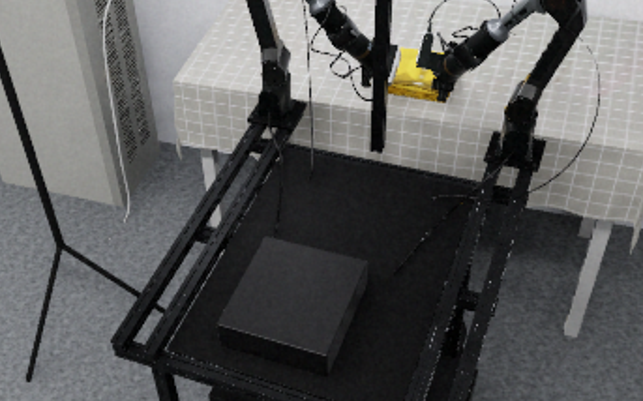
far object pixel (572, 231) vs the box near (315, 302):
pixel (572, 231)
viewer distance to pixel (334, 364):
1.68 m
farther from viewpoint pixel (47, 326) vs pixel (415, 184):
pixel (47, 326)
